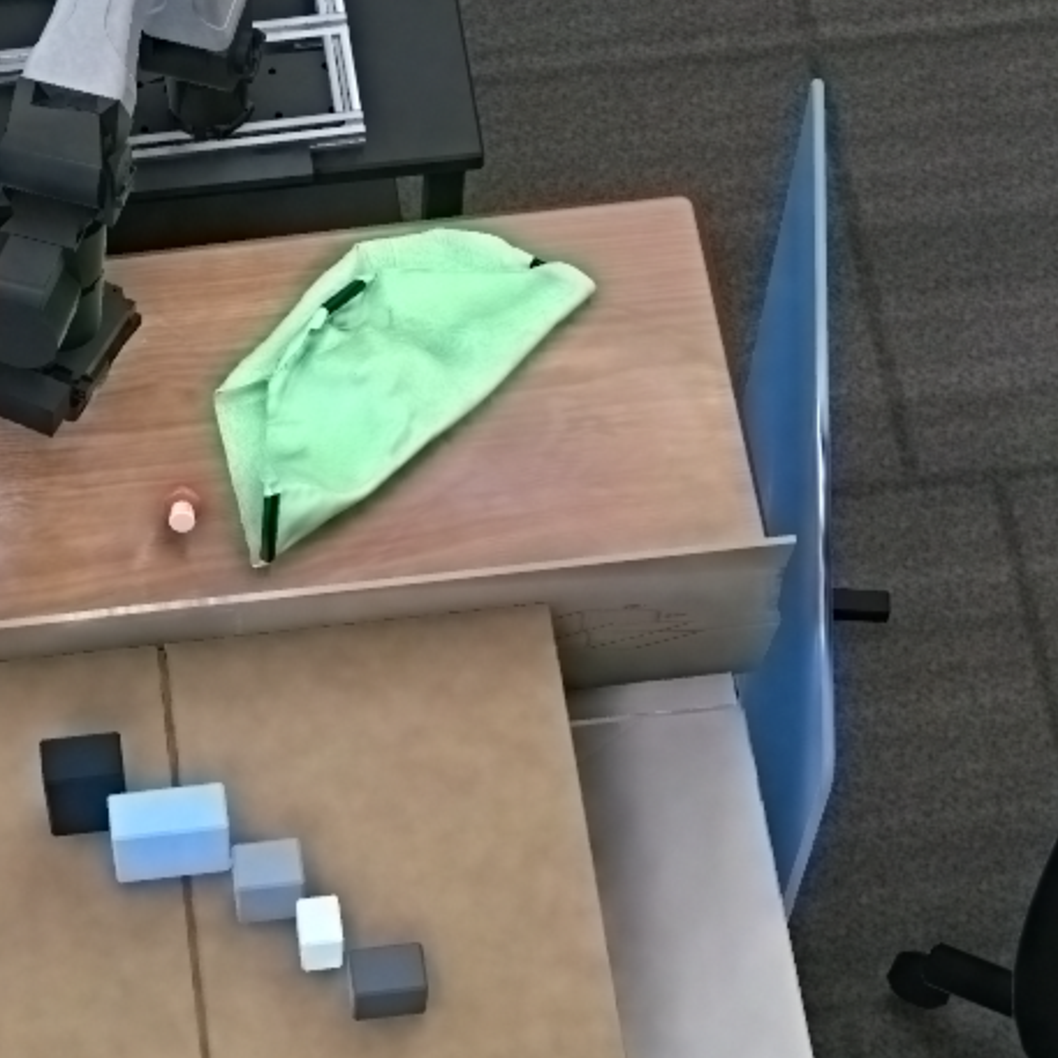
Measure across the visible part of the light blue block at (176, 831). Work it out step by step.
Physical size ≈ 7.1 cm
Opposite edges: (111, 839), (228, 826)
Size in the image = √((228 - 111)² + (839 - 826)²) = 118 px
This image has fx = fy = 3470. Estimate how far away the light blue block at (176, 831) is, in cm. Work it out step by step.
Distance from the camera = focal length × physical size / size in the image = 3470 × 7.1 / 118 = 208.8 cm
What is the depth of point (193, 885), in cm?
213.2
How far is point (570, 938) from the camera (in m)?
2.11
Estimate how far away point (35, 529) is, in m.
2.36
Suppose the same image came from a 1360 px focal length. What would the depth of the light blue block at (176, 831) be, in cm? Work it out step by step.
Distance from the camera = focal length × physical size / size in the image = 1360 × 7.1 / 118 = 81.8 cm
